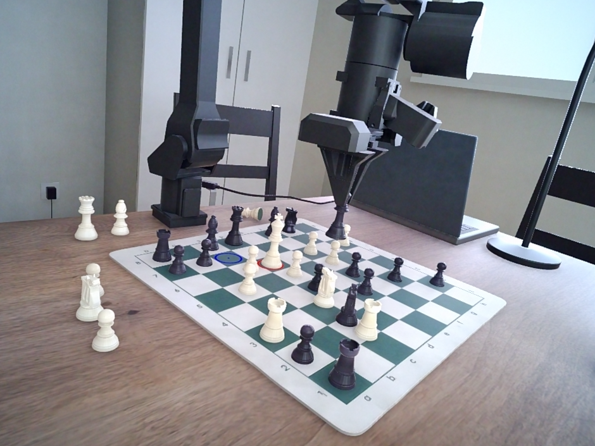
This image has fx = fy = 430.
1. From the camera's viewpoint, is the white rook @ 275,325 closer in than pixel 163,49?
Yes.
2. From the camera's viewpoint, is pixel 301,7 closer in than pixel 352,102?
No.
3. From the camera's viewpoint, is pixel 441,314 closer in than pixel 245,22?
Yes.
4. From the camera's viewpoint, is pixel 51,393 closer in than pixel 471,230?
Yes.
